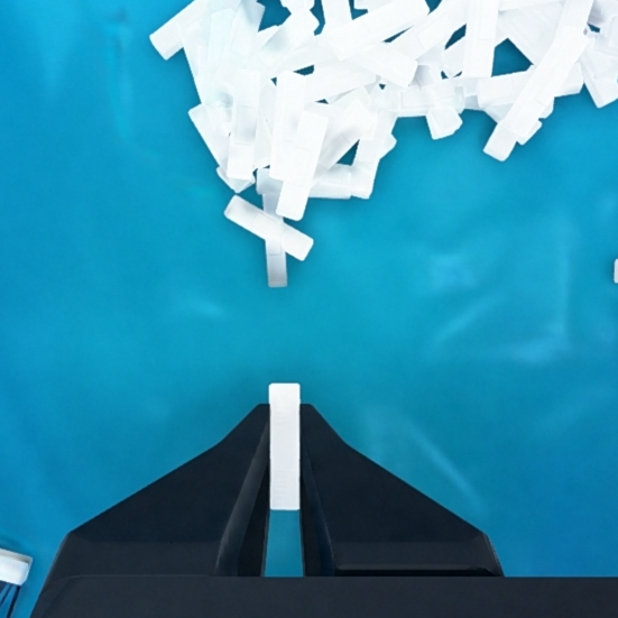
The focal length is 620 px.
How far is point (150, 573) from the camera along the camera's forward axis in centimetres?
6.6

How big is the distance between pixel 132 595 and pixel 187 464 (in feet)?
0.112

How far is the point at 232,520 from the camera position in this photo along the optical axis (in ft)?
0.264

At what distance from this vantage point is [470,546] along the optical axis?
7.1 centimetres

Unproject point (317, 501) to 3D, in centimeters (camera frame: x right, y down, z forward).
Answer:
(0.1, 2.8, 8.8)

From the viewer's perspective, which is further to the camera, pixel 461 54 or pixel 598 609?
pixel 461 54

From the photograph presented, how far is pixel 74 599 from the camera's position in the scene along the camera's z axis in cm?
6.3

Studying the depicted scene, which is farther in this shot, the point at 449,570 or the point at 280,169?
the point at 280,169

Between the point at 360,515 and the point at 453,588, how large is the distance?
0.053 feet

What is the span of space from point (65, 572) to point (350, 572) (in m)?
0.031

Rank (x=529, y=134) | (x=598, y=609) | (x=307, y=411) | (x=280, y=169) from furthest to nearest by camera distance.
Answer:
(x=529, y=134)
(x=280, y=169)
(x=307, y=411)
(x=598, y=609)

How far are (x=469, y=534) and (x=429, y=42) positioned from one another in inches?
6.28

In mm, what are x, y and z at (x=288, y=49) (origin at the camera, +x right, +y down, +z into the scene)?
(-6, -75, 185)

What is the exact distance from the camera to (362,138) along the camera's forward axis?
0.190 meters

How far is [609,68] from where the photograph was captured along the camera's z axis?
20.1 centimetres

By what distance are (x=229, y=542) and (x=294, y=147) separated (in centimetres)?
12.6

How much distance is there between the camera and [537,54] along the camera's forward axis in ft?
0.651

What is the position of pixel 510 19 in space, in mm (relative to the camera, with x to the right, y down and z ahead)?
(61, -87, 195)

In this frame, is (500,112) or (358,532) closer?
(358,532)

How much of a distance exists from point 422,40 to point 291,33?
3.9 centimetres

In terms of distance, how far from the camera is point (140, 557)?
6.8 cm

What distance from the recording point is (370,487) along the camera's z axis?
89mm

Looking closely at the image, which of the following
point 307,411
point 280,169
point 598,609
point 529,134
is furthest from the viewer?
point 529,134
